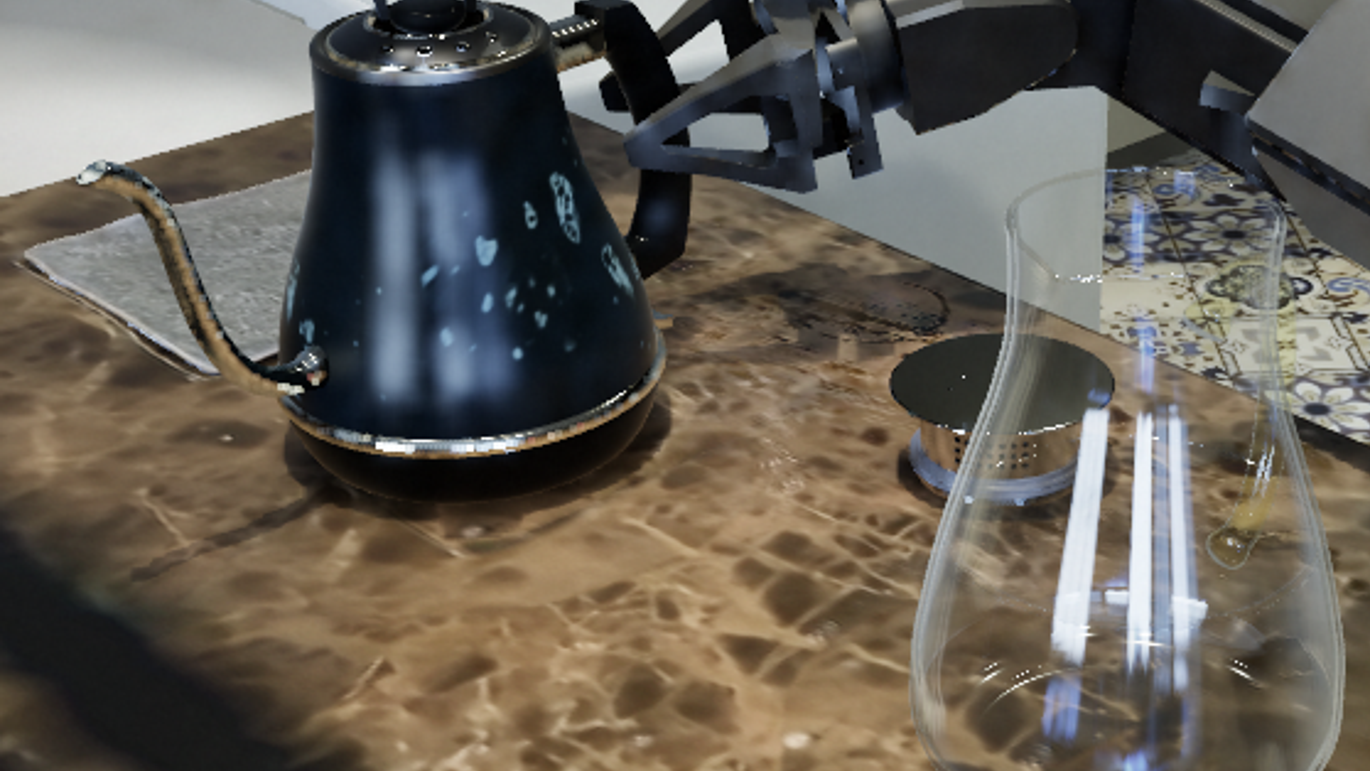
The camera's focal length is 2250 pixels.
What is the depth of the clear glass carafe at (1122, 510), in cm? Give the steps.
Physical size: about 11.5 cm
Edges: (942, 510), (1318, 510)
Apparent size = 1318 - 942 = 376 px
Depth = focal length * physical size / apparent size = 2250 * 11.5 / 376 = 68.8 cm
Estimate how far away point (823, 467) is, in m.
0.921
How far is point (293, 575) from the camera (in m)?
0.852
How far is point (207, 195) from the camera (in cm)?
117.7
